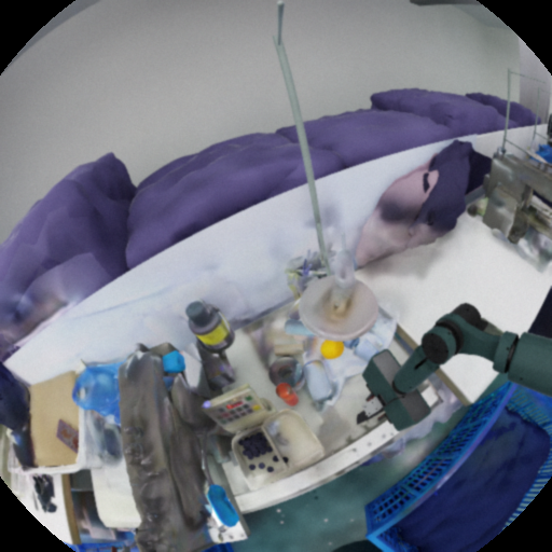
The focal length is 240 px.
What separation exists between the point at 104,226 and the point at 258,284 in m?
0.48

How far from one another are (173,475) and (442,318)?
446 millimetres

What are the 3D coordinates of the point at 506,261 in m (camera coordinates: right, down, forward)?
(0.873, -0.055, 0.586)

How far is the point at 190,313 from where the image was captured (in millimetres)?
455

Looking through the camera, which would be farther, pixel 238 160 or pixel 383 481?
pixel 383 481

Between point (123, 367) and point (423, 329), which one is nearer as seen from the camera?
point (123, 367)

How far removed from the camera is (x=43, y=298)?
447mm

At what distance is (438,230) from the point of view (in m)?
0.66

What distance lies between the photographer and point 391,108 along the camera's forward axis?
0.98 meters

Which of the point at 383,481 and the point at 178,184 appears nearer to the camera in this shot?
the point at 178,184

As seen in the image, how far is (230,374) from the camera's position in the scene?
1.686 feet

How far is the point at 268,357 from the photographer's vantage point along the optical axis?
2.176 ft

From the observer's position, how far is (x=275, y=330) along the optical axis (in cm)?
72.1

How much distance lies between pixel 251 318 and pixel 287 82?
0.68 m

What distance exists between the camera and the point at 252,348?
0.69m

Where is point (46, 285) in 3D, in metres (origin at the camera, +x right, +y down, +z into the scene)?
(-0.650, 0.026, 0.441)

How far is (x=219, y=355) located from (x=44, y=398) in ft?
2.76
